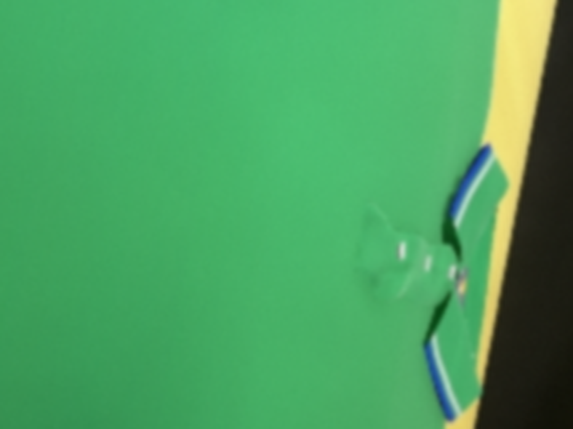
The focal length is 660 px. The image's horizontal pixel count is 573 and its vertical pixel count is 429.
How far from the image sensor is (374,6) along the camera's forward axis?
0.292 m

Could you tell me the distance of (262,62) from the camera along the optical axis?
21.3 cm

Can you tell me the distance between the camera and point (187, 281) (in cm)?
18.2

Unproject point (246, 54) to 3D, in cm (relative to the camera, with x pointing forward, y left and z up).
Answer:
(20.4, 1.3, 4.7)

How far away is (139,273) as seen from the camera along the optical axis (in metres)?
0.163

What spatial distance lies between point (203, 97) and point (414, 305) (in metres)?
0.226

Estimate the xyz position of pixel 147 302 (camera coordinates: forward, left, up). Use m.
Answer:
(0.166, 0.036, -0.023)

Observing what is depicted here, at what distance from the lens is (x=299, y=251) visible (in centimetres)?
24.5

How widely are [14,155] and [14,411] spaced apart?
0.174 ft

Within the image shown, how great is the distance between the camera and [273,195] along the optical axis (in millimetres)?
225

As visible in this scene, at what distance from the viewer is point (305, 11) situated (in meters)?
0.237

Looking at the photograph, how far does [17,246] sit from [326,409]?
180mm

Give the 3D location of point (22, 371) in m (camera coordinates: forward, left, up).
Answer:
(0.128, 0.055, -0.033)

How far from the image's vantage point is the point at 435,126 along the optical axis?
1.258 ft

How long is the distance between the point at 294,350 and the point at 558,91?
0.682 metres

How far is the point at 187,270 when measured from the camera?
0.182 m
